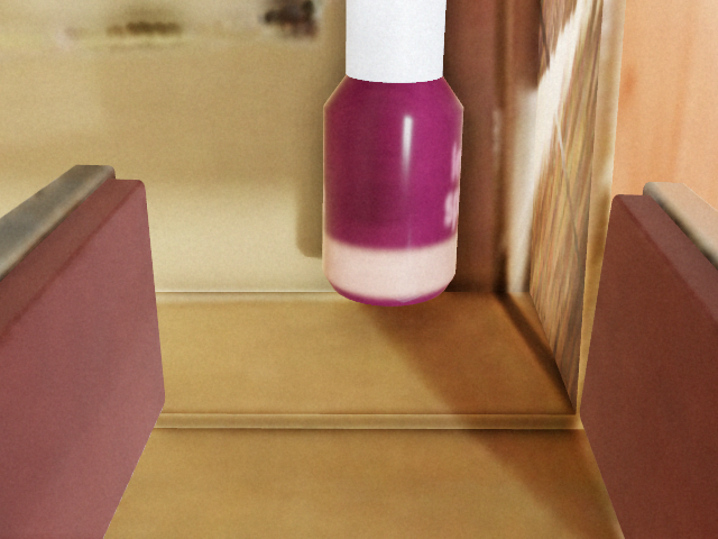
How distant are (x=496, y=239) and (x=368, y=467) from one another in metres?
0.08

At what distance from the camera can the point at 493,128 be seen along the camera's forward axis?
19.4 centimetres

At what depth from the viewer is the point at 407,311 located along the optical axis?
7.95 inches

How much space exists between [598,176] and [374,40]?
0.05 metres

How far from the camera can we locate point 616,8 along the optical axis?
0.13 meters

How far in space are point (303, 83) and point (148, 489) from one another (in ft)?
0.32

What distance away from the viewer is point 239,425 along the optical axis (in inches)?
6.41

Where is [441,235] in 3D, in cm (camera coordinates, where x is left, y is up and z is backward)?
(-1.8, 0.8, -17.7)

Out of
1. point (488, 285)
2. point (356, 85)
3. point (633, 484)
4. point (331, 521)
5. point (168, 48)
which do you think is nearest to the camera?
point (633, 484)

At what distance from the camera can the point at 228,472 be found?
0.490 feet

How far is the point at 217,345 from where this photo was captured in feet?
0.61

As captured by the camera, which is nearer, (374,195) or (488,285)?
(374,195)

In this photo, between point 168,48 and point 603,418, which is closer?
point 603,418

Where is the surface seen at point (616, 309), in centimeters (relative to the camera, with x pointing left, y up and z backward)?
(-2.2, -0.3, -6.8)

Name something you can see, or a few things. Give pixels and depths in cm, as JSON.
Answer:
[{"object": "purple spray bottle", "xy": [415, 204], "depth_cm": 17.1}]

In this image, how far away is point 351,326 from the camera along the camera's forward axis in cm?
19.5

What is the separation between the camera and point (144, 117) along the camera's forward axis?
19.5 cm

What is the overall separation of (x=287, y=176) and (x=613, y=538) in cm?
11.3
